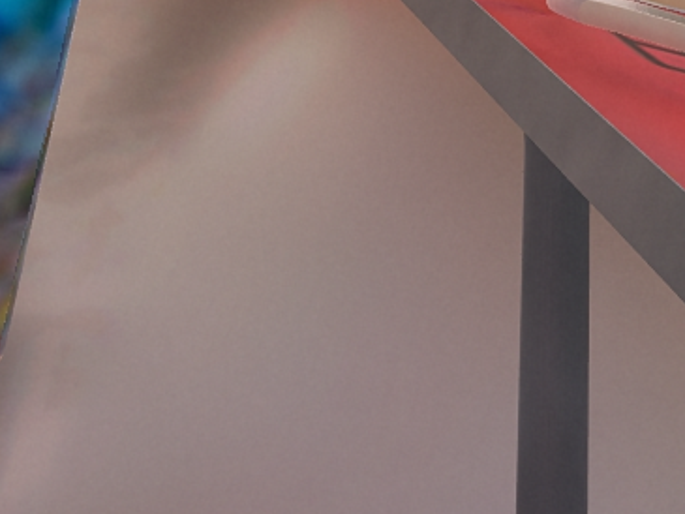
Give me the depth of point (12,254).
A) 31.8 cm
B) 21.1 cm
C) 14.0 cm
B

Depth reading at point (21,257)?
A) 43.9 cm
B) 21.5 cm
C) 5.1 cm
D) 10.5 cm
B

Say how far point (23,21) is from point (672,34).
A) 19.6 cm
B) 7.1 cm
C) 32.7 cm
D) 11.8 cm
A

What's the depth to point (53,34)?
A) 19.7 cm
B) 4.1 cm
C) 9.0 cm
A

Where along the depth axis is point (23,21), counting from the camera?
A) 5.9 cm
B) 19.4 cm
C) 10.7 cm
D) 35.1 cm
B

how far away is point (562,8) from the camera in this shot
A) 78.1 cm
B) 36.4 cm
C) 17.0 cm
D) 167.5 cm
B

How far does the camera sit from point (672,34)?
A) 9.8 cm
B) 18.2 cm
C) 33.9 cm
C

